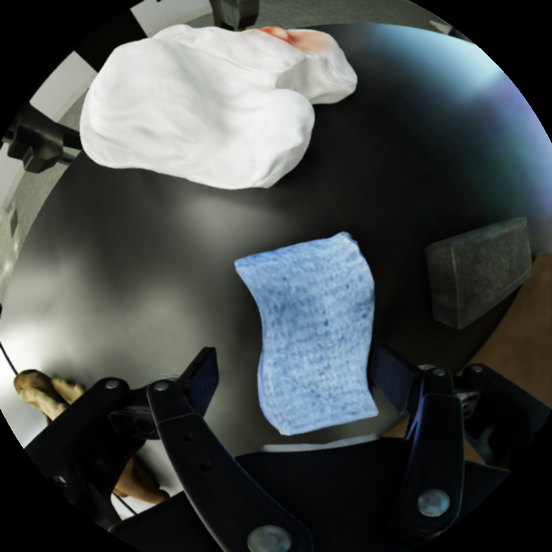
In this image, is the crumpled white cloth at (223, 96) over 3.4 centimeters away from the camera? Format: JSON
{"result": true}

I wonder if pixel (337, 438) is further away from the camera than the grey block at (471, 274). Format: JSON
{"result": true}

